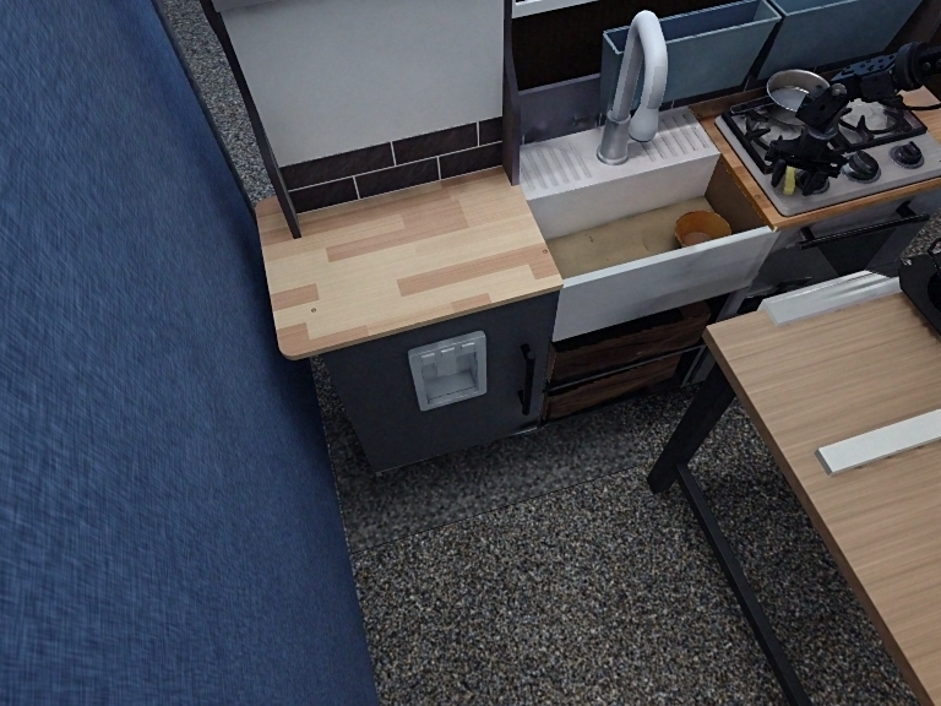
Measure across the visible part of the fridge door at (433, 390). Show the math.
True span ≈ 33.7 cm
Opposite edges: (347, 413), (546, 360)
Apparent span = √((546 − 347)² + (413 − 360)²) = 206 px
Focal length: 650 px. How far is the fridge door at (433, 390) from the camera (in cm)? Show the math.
Distance = focal length × true span ÷ apparent span = 650 × 33.7 ÷ 206 = 106.3 cm
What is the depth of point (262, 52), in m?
0.75
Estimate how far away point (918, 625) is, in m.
0.67
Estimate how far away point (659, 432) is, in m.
1.35
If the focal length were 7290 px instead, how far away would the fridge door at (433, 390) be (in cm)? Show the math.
Distance = focal length × true span ÷ apparent span = 7290 × 33.7 ÷ 206 = 1192.6 cm
